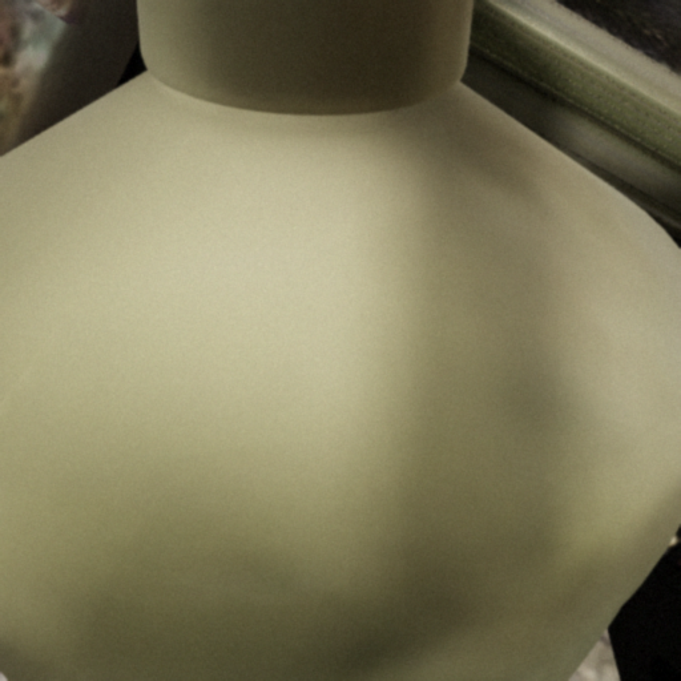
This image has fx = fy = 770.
the surface at (660, 117) left-right offset relative to the gripper: right: 81 millimeters
the surface at (643, 76) left-right offset relative to the gripper: right: 76 millimeters
offset from gripper axis to the surface at (604, 116): right: 67 millimeters, up: 51 millimeters
